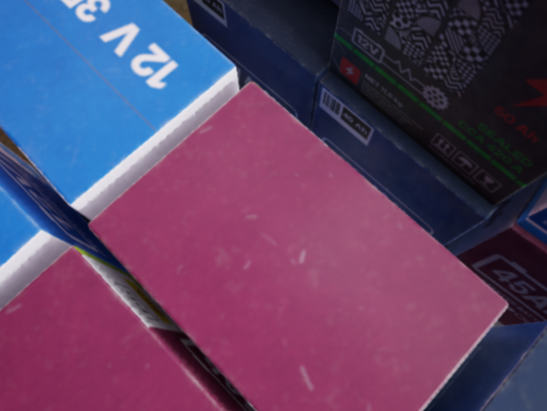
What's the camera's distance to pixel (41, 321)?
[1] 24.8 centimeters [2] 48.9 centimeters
[1] 24.8 centimeters
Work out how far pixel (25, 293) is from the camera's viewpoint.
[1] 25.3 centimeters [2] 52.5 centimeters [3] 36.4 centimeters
[1] 25.3 centimeters
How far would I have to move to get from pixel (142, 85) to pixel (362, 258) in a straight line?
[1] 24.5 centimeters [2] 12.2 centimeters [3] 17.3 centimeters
[3] 17.3 centimeters
